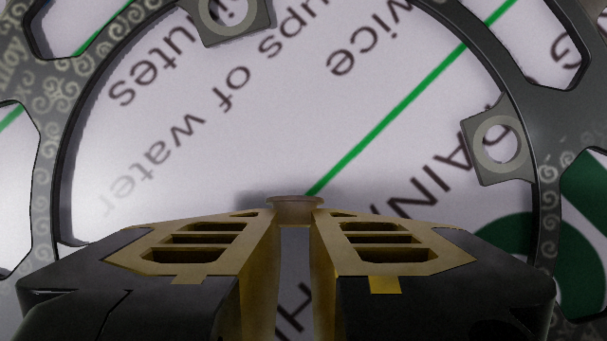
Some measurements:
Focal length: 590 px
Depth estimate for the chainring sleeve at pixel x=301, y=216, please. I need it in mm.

123 millimetres

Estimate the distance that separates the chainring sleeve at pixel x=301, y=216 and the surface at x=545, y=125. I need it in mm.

60 millimetres

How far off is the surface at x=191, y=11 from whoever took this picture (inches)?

5.2 inches

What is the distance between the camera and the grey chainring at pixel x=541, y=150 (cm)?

13.3 centimetres

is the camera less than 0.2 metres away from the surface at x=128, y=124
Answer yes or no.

yes

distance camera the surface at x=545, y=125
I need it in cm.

13.3 centimetres

